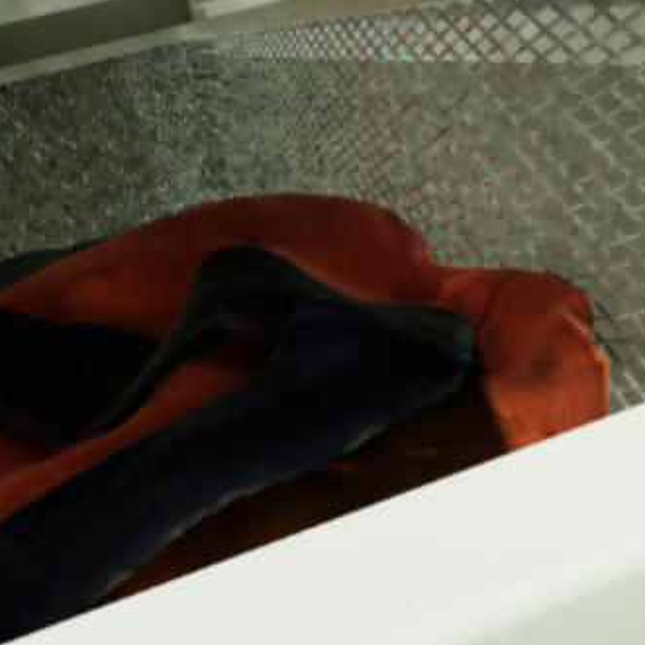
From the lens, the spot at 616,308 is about 20.9 cm away.
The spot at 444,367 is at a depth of 10.8 cm.
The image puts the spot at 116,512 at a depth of 8.6 cm.
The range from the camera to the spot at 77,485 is 9.7 cm.
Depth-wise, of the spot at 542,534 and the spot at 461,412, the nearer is the spot at 542,534.
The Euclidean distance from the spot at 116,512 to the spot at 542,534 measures 6.2 cm.
